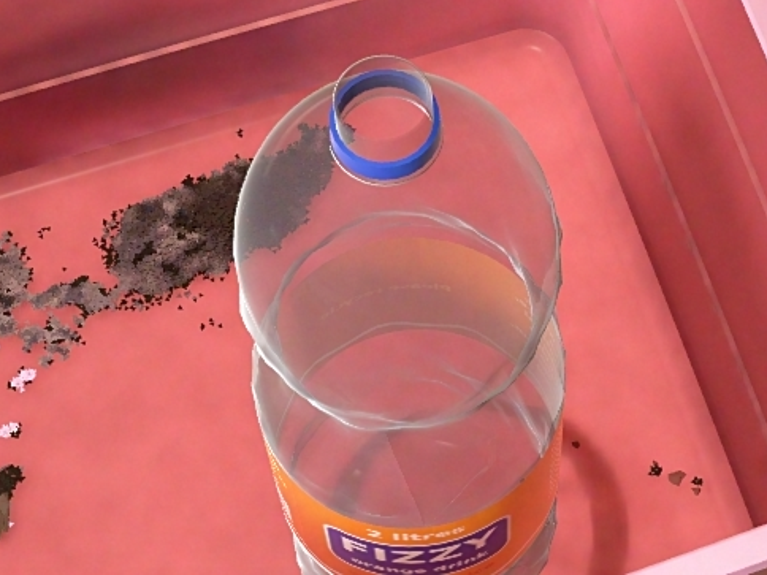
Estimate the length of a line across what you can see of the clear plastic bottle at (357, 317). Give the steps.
Physical size ≈ 9.2 cm
Edge pixels: (244, 320), (555, 312)
Apparent size = √((555 - 244)² + (320 - 312)²) = 311 px
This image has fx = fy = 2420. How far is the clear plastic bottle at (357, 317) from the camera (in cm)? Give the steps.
Distance = focal length × physical size / apparent size = 2420 × 9.2 / 311 = 71.6 cm
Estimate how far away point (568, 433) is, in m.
0.993
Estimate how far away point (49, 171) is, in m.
1.038
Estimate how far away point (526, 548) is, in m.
0.878
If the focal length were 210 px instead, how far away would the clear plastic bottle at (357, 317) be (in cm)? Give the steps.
Distance = focal length × physical size / apparent size = 210 × 9.2 / 311 = 6.2 cm
